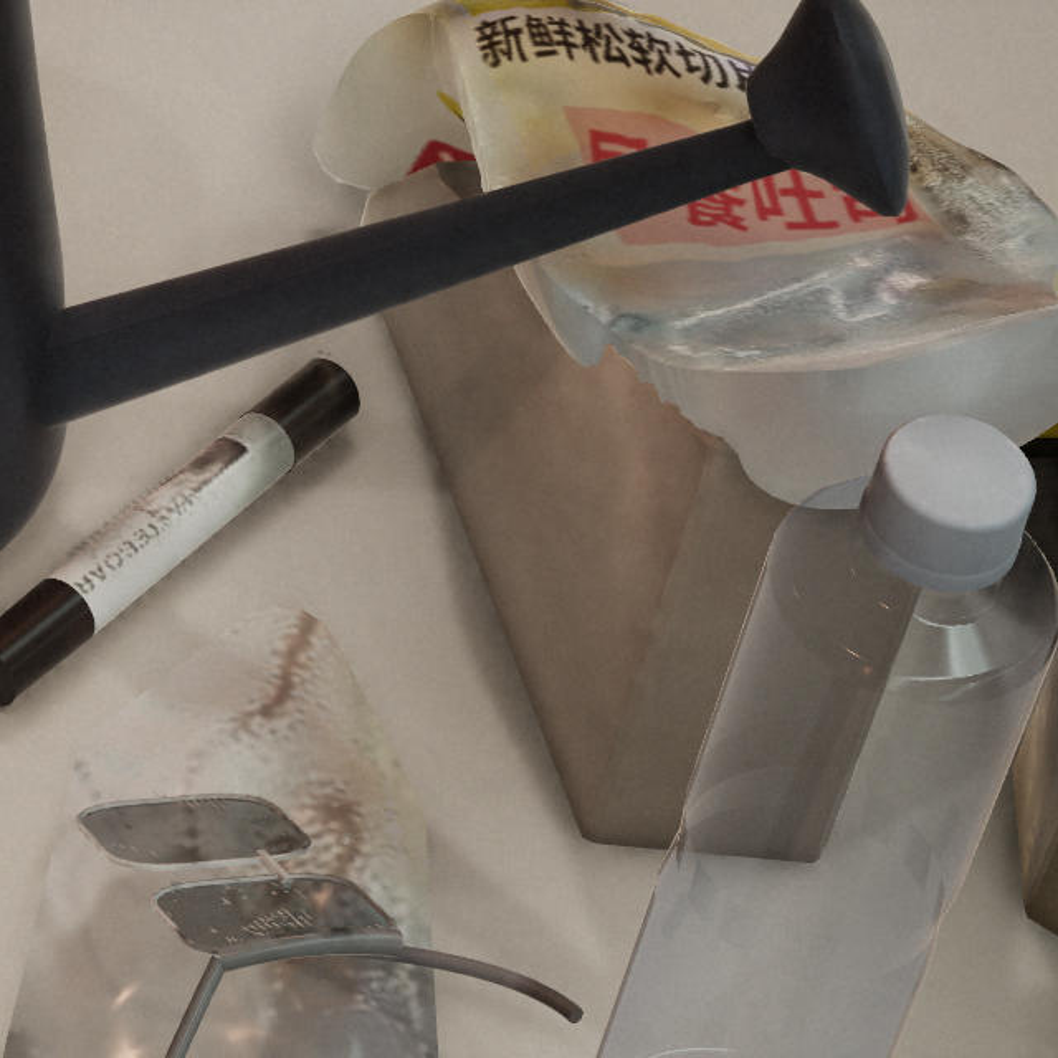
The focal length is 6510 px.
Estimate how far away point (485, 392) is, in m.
1.56
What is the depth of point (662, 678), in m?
1.48
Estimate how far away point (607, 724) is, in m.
1.51
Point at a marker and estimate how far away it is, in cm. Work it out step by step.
Position in the image: (73, 599)
Edge pixels: (131, 497), (183, 559)
Span in pixels = √((183 - 131)² + (559 - 497)²) = 81 px
True span ≈ 1.9 cm
Distance from the camera = focal length · true span / span in pixels = 6510 · 1.9 / 81 = 152.7 cm
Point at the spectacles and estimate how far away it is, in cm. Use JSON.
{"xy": [233, 921], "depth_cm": 140.9}
